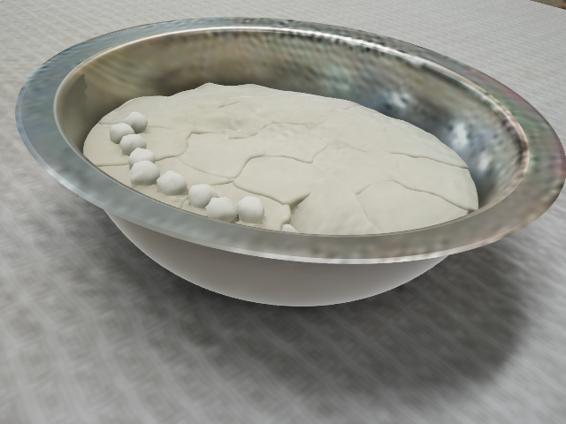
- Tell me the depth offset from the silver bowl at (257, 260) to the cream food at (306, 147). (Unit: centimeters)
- The gap is 4.3 centimetres.
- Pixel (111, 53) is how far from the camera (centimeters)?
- Pixel (111, 53) sits about 15.7 centimetres away.
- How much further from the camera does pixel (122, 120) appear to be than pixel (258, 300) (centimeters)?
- Close to 3.1 centimetres.
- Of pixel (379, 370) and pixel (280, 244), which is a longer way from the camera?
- Pixel (379, 370), by depth.
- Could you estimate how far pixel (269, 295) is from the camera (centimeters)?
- It's 11.3 centimetres away.
